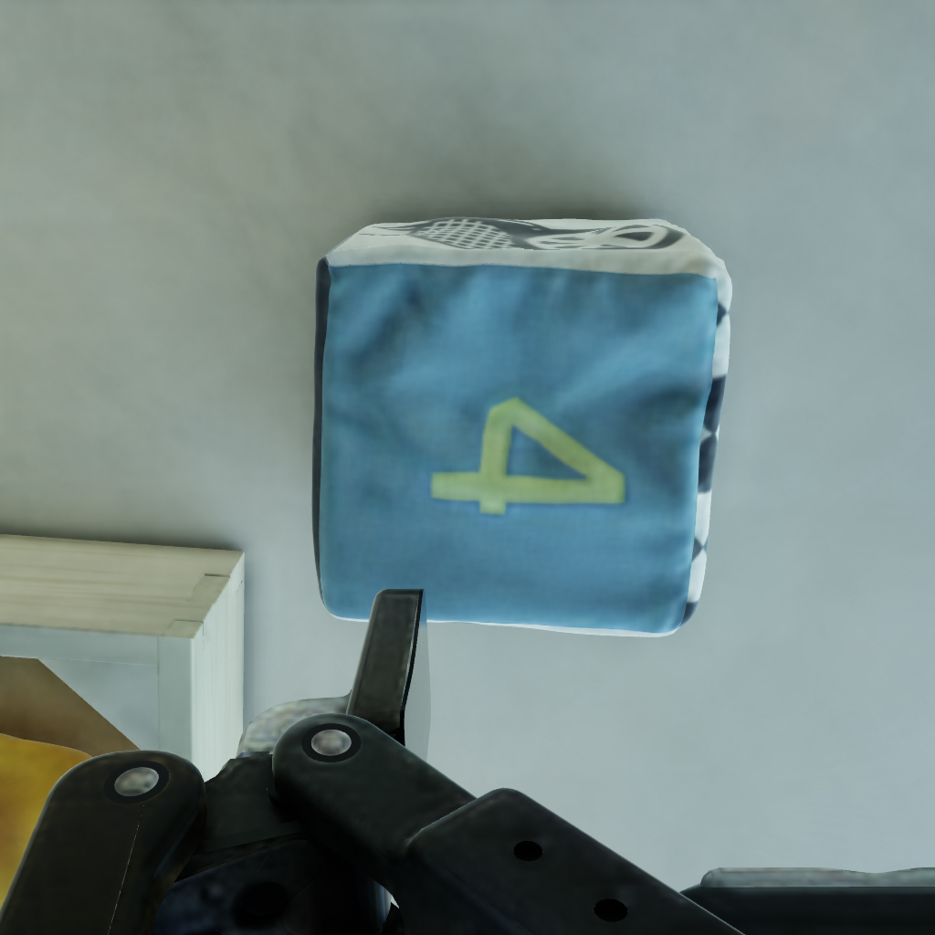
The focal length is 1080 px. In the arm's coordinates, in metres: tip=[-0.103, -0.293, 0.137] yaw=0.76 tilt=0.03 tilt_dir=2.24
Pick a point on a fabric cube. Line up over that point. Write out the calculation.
Fabric cube: pixel (489, 422)
Where the gripper would land: (668, 510)
Gap right in the picture: about -0.034 m
Gap up in the picture: about 0.018 m
Picture right, in the arm's axes = (cos(yaw), sin(yaw)) = (cos(0.76), sin(0.76)) = (0.725, 0.689)
Picture up, in the arm's axes = (-sin(yaw), cos(yaw)) = (-0.689, 0.725)
Move = gap right * picture right + gap up * picture up = -0.034 * (0.725, 0.689) + 0.018 * (-0.689, 0.725) = (-0.037, -0.010) m
Goal = tip + move = (-0.103, -0.293) + (-0.037, -0.010) = (-0.140, -0.303) m
Length of the move = sqrt((-0.037)^2 + (-0.010)^2) = 0.038 m
Lined up already (within 0.02 m)? 0.038 >= 0.02, so no
